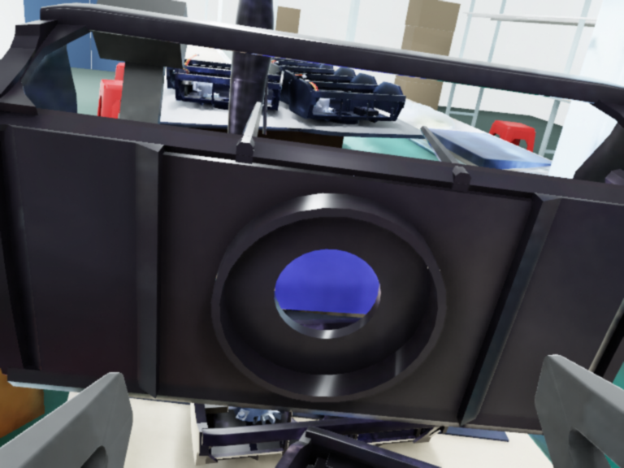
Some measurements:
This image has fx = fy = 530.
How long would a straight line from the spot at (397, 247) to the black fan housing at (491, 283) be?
2.9 cm.
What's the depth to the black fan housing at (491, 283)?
14.1 cm.
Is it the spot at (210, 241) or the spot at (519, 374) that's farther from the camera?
The spot at (519, 374).
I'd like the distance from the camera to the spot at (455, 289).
14.2 cm.
